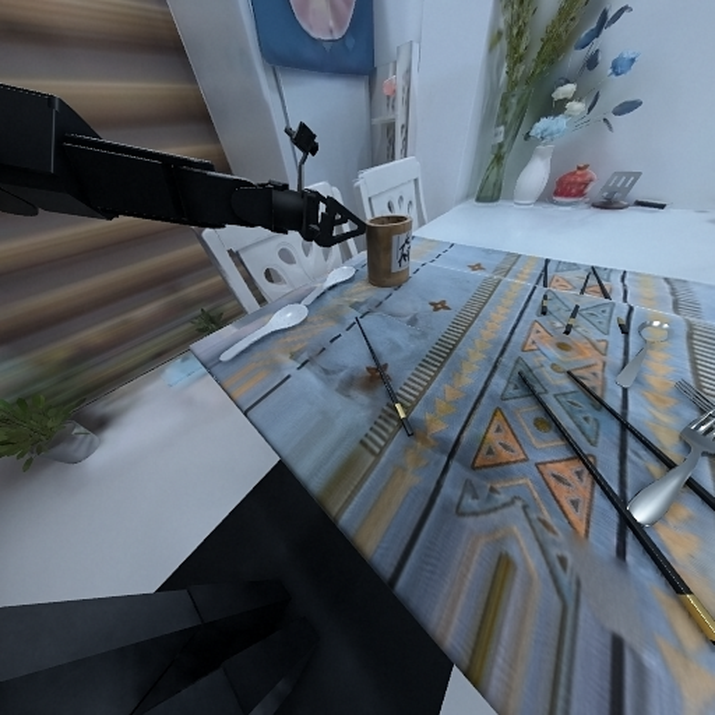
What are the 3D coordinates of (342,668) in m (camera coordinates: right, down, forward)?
(-0.029, 0.622, 0.436)

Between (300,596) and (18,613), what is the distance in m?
0.54

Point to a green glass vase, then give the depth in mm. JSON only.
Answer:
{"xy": [492, 192], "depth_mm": 856}

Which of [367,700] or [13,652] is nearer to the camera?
[13,652]

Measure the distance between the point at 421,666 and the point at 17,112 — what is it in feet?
3.38

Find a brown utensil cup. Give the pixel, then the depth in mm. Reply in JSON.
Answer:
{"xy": [397, 233], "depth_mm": 403}

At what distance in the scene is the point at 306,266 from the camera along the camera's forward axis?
570 mm

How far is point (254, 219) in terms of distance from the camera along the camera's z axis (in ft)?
1.06

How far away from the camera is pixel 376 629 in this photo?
467 millimetres

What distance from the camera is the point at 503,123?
735mm

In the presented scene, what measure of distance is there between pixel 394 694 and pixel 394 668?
1.16 inches

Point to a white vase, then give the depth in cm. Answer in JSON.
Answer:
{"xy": [527, 189], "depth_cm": 77.9}

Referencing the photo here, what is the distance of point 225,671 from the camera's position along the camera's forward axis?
236 mm

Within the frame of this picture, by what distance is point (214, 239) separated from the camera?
0.41 metres

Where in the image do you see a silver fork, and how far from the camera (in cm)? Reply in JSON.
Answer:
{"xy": [647, 499], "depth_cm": 18.5}

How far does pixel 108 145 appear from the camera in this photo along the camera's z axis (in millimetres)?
260

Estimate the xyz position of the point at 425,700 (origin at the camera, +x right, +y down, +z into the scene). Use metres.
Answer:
(0.126, 0.636, 0.404)

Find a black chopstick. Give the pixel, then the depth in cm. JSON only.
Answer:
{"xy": [644, 538], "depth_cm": 16.8}

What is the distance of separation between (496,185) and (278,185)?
0.93 m

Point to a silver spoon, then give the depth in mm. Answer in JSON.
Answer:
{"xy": [633, 372], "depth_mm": 272}

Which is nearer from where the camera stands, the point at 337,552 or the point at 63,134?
the point at 63,134

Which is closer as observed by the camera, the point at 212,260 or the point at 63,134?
the point at 63,134

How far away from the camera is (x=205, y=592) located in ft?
0.99
